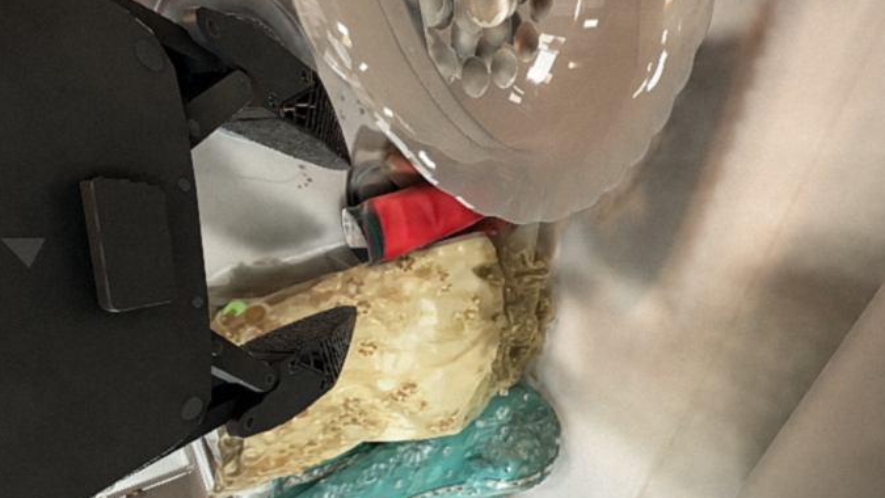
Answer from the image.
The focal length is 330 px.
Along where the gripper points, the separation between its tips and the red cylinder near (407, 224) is 42 mm.
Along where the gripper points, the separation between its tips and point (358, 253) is 53 mm.
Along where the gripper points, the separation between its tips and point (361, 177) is 53 mm.
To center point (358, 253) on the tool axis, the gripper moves 23 mm left and 11 mm down.
